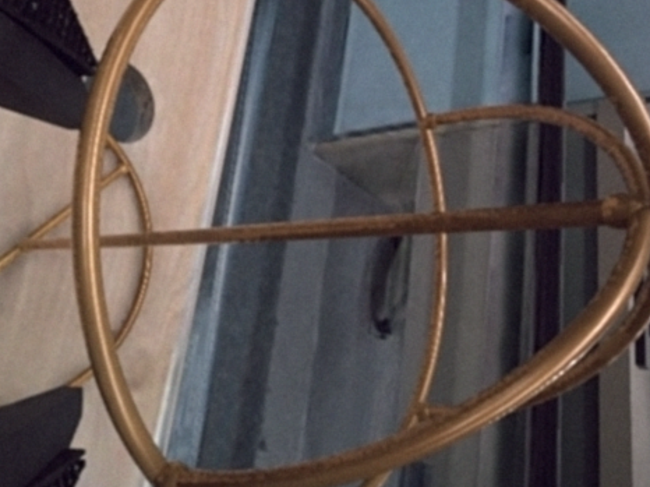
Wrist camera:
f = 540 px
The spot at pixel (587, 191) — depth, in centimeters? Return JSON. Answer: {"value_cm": 116.9}
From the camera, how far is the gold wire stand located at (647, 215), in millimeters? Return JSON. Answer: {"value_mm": 107}
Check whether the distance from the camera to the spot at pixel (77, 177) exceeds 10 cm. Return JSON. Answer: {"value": false}
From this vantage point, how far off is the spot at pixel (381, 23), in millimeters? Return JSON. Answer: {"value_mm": 178}
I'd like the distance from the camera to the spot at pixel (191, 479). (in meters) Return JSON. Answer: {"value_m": 0.093}
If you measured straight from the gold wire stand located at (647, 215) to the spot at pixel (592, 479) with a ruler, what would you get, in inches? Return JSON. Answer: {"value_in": 44.0}
